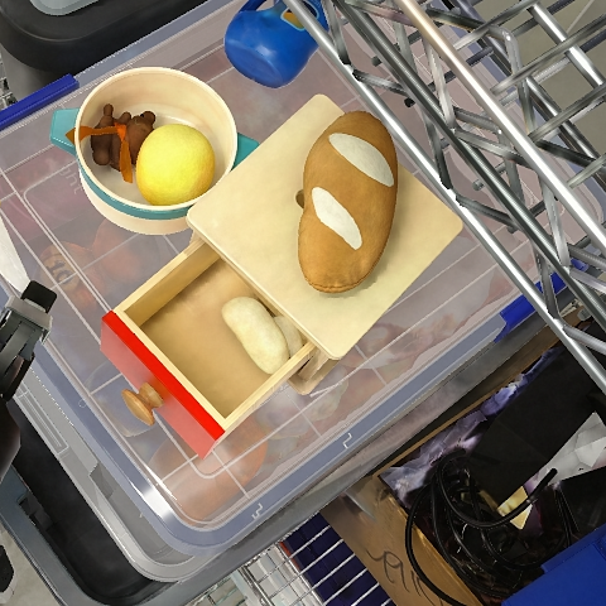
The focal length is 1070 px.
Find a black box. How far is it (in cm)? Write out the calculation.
Position in the image: (548, 409)
Opposite edges: (506, 406), (555, 455)
Size in the image = sqrt((555 - 506)**2 + (455 - 406)**2) = 69 px
True size ~ 5.7 cm
Distance = focal length * true size / size in the image = 1070 * 5.7 / 69 = 88.4 cm
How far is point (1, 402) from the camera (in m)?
0.650
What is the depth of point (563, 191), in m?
0.341
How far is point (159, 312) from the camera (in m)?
0.821
